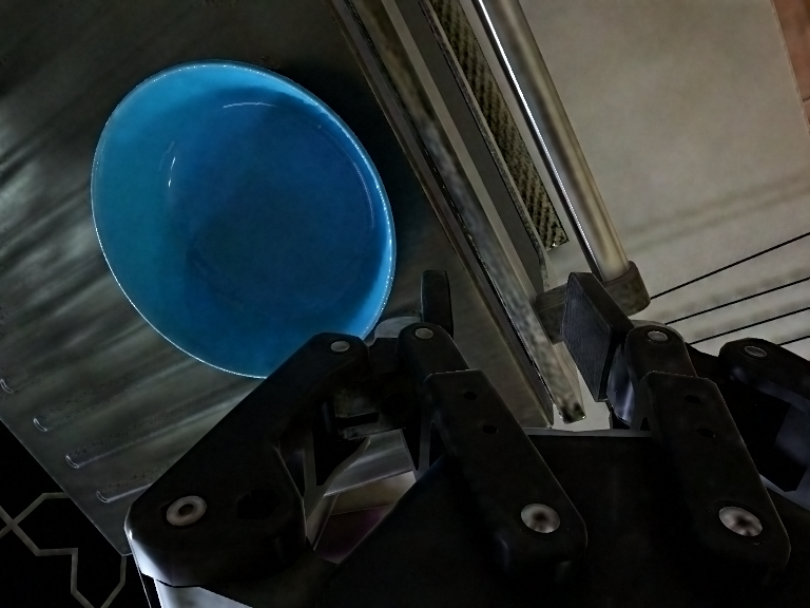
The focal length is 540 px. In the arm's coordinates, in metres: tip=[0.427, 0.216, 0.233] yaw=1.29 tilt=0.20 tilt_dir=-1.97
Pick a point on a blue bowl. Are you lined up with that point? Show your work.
Blue bowl: pixel (230, 151)
Spot straight below the gripper: (515, 148)
Error right in the image: about -0.114 m
Error up in the image: about 0.032 m
Image right, in the arm's axes = (cos(yaw), sin(yaw)) = (cos(1.29), sin(1.29)) = (0.277, 0.961)
Image up, in the arm's axes = (-sin(yaw), cos(yaw)) = (-0.961, 0.277)
Move = error right * image right + error up * image up = -0.114 * (0.277, 0.961) + 0.032 * (-0.961, 0.277) = (-0.062, -0.101) m
New position = tip + move = (0.427, 0.216) + (-0.062, -0.101) = (0.365, 0.115) m
Distance to move = sqrt((-0.062)^2 + (-0.101)^2) = 0.119 m
Lined up (within 0.02 m)? 0.119 >= 0.02, so no
